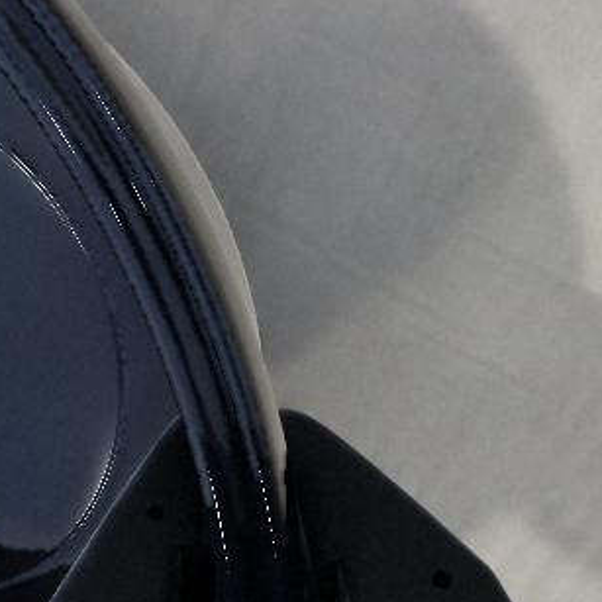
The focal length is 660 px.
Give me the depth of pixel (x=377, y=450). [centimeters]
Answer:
around 13.5 centimeters
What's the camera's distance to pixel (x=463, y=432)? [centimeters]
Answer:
around 13.1 centimeters
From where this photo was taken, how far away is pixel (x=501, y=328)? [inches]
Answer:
around 4.9 inches
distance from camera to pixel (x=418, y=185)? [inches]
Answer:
around 4.6 inches
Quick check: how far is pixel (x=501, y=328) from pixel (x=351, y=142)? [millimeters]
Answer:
around 44 millimeters
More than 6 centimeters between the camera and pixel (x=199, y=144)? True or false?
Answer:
true
